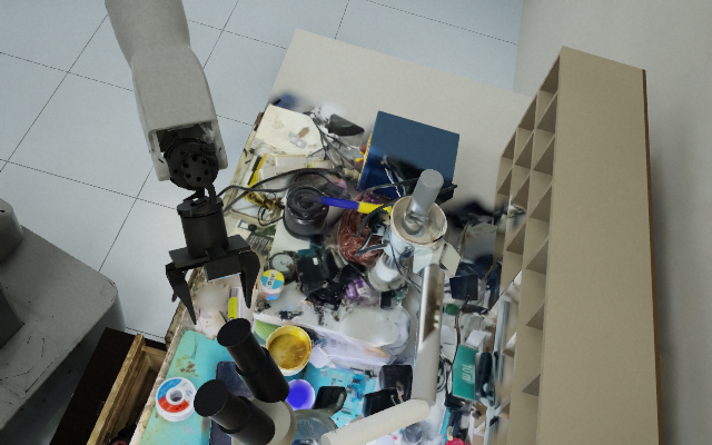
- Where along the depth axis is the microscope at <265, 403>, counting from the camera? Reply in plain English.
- It's roughly 69.8 cm from the lens.
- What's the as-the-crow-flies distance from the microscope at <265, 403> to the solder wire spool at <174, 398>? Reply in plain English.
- Approximately 33.6 cm.
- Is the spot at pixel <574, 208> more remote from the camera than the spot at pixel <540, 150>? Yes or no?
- no
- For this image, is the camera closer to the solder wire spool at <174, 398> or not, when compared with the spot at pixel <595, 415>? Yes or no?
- no
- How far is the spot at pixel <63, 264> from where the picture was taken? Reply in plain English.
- Approximately 159.8 cm.
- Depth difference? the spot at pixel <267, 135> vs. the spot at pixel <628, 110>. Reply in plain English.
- Depth difference is 22.3 cm.
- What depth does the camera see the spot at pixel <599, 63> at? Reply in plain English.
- The spot at pixel <599, 63> sits about 110.1 cm away.
